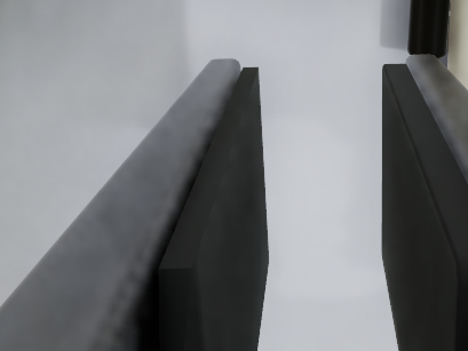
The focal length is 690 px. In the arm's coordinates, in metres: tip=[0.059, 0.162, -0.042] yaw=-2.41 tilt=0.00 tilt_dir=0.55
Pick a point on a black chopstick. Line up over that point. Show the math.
Black chopstick: at (438, 0)
Where the gripper would land: (323, 85)
Gap right in the picture ≈ 0.020 m
Gap up in the picture ≈ 0.017 m
Picture right, in the arm's axes = (cos(yaw), sin(yaw)) = (cos(-2.41), sin(-2.41)) = (-0.744, -0.668)
Picture up, in the arm's axes = (-sin(yaw), cos(yaw)) = (0.668, -0.744)
Move = gap right * picture right + gap up * picture up = 0.020 * (-0.744, -0.668) + 0.017 * (0.668, -0.744) = (-0.004, -0.026) m
Goal = tip + move = (0.059, 0.162) + (-0.004, -0.026) = (0.055, 0.136) m
Distance to move = sqrt((-0.004)^2 + (-0.026)^2) = 0.026 m
Already lined up (within 0.02 m)? 0.026 >= 0.02, so no
